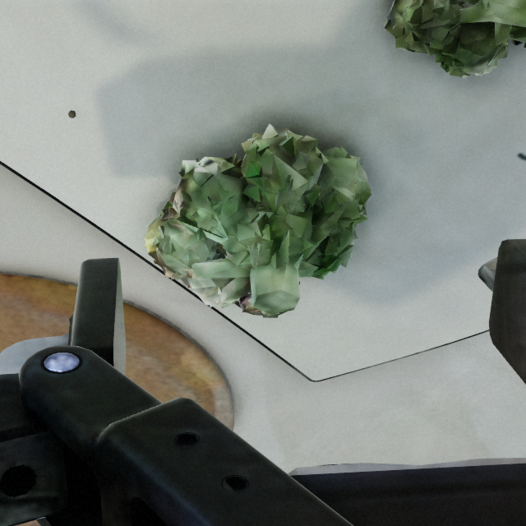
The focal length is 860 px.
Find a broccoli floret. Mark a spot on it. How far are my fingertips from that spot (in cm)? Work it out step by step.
Where the fingertips would meet: at (302, 275), depth: about 17.2 cm
Broccoli floret: at (302, 218), depth: about 21.1 cm
Ahead = object depth - fingertip depth = 21.1 - 17.2 = 3.9 cm
Right of the fingertips: about 0.7 cm
Down from the fingertips: about -1.4 cm
Straight-line distance = sqrt(ahead^2 + right^2 + down^2) = sqrt(3.9^2 + 0.7^2 + (-1.4)^2) = 4.2 cm
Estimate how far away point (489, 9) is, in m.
0.175
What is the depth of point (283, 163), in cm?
20.5
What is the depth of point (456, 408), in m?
0.341
